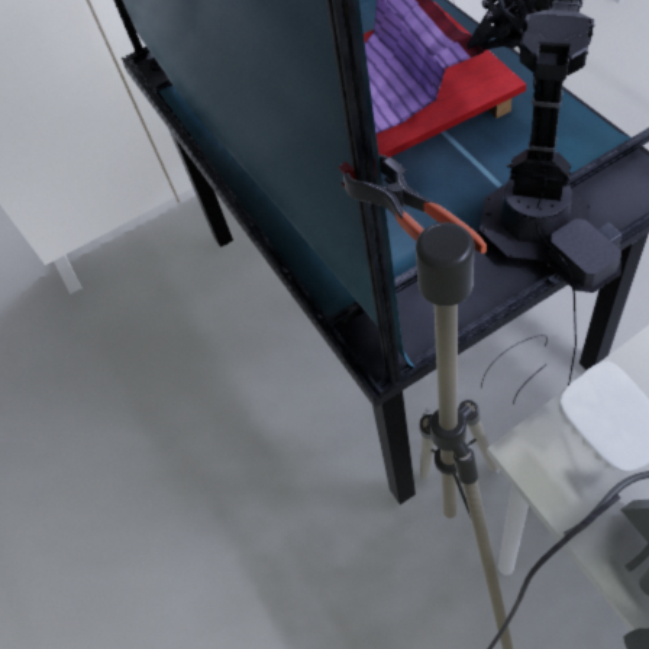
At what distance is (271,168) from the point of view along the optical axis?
137.8cm

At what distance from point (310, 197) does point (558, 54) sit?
44.1 cm

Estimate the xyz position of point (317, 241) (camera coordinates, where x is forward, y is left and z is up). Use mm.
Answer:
(1364, 12, 151)

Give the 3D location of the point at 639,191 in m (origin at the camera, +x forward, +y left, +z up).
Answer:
(1.509, -0.638, 0.269)

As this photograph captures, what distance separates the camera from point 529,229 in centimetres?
140.6

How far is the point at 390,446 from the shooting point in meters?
1.668

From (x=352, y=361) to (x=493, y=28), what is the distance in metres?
0.709

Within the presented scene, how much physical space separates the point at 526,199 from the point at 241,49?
599mm

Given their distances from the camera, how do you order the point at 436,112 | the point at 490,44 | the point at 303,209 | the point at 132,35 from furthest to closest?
the point at 132,35 > the point at 436,112 > the point at 490,44 > the point at 303,209

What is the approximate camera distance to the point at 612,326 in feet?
6.238

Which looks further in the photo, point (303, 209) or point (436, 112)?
point (436, 112)

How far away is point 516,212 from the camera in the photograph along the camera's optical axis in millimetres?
1397

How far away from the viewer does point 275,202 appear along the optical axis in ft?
4.960

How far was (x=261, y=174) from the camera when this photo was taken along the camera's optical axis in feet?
4.860

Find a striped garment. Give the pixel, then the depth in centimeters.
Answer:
[413,65], 163.0 centimeters

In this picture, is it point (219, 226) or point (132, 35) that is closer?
point (132, 35)

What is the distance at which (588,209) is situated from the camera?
1.458 metres

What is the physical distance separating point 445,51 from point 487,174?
27.2 centimetres
